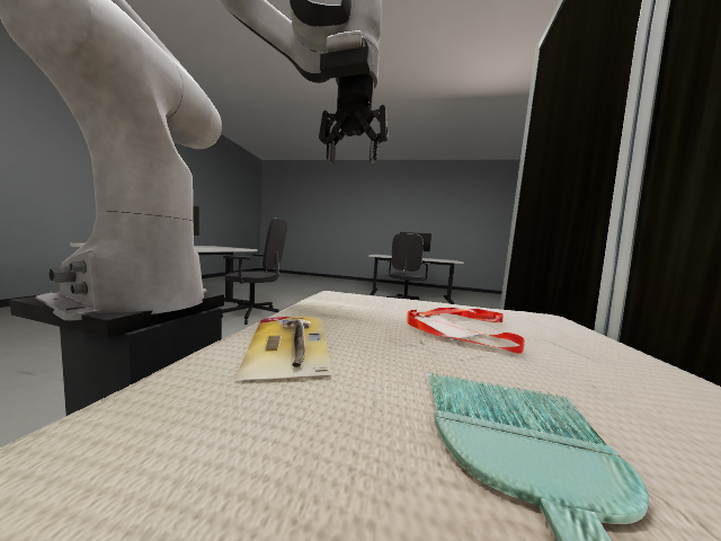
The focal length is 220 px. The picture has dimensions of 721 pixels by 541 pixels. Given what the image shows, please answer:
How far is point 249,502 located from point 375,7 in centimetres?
69.5

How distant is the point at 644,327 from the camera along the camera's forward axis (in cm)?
39.9

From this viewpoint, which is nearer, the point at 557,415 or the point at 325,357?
the point at 557,415

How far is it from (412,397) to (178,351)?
36.4cm

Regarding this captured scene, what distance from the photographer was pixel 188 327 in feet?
1.191

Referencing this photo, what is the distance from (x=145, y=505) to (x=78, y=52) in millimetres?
409

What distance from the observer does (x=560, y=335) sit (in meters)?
0.399

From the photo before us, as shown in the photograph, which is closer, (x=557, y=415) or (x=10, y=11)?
(x=557, y=415)

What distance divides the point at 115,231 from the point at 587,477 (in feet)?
1.718

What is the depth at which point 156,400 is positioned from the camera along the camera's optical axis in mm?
176

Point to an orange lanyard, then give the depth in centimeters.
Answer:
(451, 327), 38.1 centimeters

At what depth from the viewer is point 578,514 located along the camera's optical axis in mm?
111

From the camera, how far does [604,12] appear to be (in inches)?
20.62

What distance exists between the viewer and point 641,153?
0.408 metres

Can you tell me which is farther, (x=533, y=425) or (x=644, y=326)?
(x=644, y=326)

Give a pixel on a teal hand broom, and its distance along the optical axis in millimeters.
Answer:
(592, 477), 130 millimeters

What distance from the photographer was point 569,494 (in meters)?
0.119

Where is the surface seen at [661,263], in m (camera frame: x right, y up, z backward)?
(0.509, 0.012, -0.378)

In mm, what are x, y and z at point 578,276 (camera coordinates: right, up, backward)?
(524, -15, -538)

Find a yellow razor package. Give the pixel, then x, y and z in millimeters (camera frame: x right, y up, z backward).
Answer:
[296, 343], at (-74, -85, -261)
